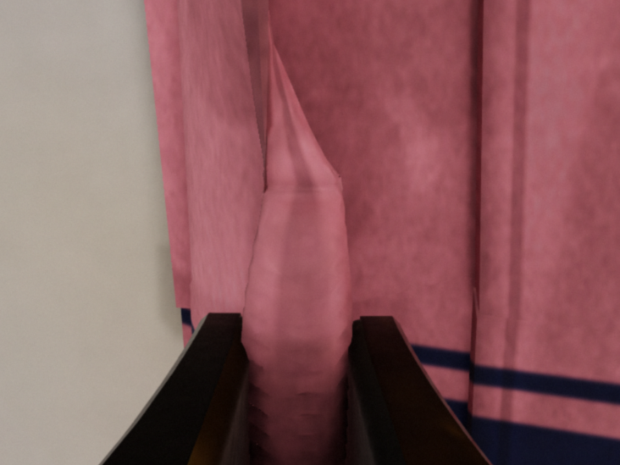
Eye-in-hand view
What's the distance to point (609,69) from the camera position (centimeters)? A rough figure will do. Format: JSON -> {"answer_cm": 12}
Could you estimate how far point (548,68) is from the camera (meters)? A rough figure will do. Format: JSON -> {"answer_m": 0.12}
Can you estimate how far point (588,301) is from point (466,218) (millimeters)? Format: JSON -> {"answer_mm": 28}
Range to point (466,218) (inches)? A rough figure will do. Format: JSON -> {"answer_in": 6}
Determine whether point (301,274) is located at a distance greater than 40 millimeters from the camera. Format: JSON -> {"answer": true}
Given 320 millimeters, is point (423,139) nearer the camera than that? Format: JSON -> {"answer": true}
